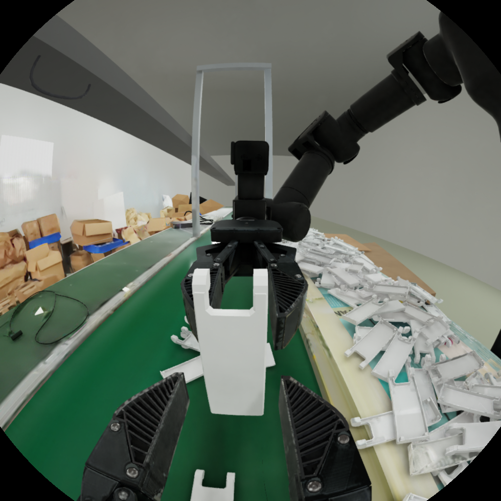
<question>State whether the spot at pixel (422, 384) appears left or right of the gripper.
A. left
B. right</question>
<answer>B</answer>
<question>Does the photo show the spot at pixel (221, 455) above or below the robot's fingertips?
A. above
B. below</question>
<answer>B</answer>
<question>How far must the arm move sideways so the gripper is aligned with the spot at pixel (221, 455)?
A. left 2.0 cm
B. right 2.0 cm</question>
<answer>A</answer>
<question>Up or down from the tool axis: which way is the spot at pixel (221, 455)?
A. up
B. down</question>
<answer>B</answer>
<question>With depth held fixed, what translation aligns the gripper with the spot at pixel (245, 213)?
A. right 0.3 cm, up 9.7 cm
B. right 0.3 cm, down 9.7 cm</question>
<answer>A</answer>
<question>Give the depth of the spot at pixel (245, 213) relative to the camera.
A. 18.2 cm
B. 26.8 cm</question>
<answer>B</answer>
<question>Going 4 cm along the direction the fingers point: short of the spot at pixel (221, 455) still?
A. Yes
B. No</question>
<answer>B</answer>
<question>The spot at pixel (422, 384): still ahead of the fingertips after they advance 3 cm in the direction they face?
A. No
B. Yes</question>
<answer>B</answer>
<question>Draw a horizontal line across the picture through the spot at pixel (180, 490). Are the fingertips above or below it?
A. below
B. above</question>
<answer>B</answer>
